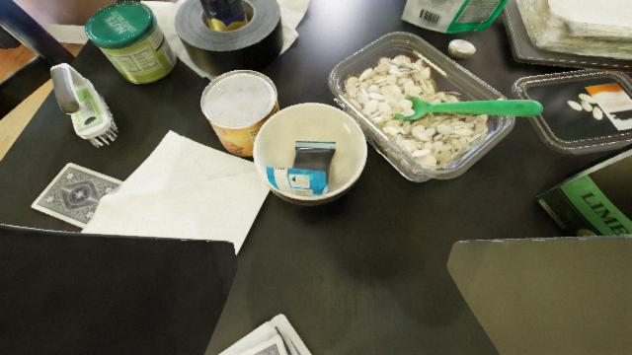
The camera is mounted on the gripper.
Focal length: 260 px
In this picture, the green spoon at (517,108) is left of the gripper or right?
Right.
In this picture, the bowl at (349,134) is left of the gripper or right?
Right.
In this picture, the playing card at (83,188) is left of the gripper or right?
Left.
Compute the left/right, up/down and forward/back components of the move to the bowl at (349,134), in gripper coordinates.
Right by 2.8 centimetres, then down by 2.8 centimetres, then forward by 21.4 centimetres.
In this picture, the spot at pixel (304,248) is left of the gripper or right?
Left.
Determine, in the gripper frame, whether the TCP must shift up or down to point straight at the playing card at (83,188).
Down.
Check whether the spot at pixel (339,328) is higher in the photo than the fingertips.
No.
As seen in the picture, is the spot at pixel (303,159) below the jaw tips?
No.
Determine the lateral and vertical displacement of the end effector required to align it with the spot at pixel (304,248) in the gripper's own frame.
Left by 2.2 centimetres, then down by 13.5 centimetres.
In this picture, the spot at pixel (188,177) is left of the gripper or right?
Left.
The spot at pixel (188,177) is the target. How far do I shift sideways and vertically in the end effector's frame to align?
Left by 16.3 centimetres, then down by 8.1 centimetres.
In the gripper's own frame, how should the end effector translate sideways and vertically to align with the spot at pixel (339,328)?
Right by 1.3 centimetres, then down by 18.0 centimetres.
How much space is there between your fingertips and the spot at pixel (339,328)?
Approximately 20.1 centimetres.
